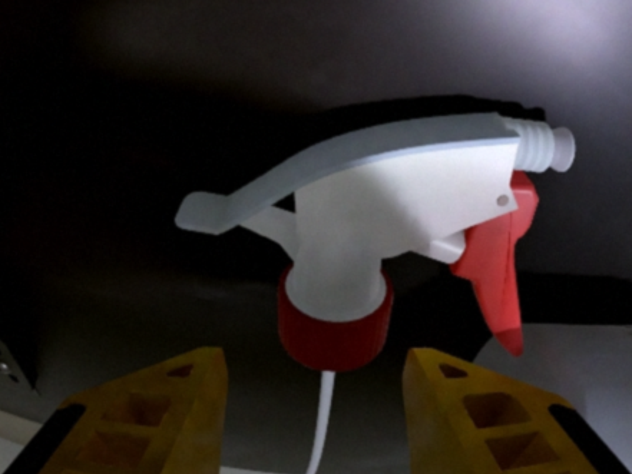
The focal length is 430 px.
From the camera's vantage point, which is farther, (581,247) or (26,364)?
(26,364)

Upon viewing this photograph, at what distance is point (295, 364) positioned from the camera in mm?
173

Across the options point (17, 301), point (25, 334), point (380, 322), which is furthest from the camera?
point (25, 334)

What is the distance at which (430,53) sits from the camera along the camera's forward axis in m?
0.08

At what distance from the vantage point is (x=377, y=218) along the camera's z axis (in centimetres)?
8.9

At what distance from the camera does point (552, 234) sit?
11.6 centimetres

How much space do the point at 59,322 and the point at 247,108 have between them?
13.2 cm

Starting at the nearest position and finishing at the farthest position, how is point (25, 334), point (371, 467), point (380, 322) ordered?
point (380, 322), point (25, 334), point (371, 467)

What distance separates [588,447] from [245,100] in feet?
0.31

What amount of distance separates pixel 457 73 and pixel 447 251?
0.131ft

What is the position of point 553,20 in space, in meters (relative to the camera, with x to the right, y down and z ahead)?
(0.049, -0.045, 0.072)

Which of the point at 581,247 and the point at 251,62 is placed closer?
the point at 251,62

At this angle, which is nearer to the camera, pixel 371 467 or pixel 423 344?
pixel 423 344

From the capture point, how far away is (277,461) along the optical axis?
293 millimetres

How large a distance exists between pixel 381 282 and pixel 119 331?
4.41 inches

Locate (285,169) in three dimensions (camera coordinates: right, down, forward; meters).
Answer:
(-0.006, -0.015, 0.092)

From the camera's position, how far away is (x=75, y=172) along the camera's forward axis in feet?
0.33

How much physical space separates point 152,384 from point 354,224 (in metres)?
0.05

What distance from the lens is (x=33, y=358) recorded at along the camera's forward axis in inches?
7.34

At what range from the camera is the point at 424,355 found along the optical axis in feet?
0.29

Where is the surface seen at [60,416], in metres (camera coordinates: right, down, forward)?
(-0.045, 0.032, 0.063)

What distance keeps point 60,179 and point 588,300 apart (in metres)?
0.18

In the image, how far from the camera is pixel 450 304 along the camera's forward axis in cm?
14.1
